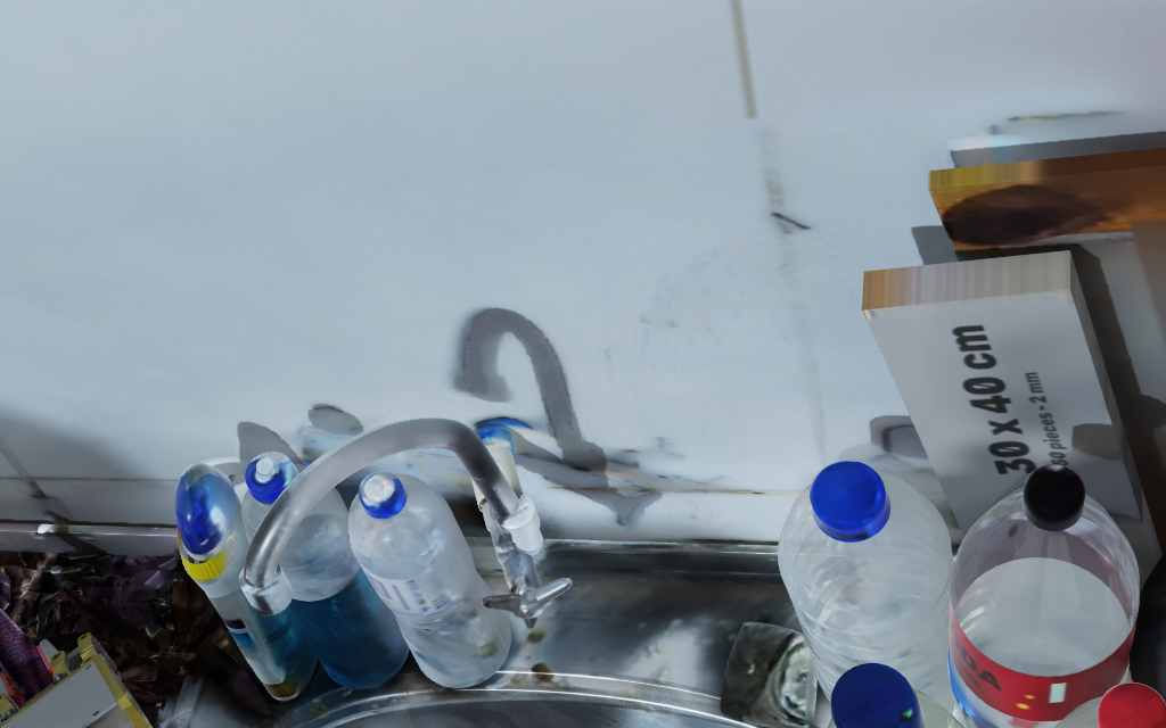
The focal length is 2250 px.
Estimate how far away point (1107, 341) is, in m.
1.157
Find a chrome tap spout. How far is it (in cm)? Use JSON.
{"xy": [290, 506], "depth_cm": 108.3}
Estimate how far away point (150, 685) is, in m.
1.509
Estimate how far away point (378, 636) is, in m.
1.448
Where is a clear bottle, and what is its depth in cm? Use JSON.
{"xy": [395, 518], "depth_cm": 131.8}
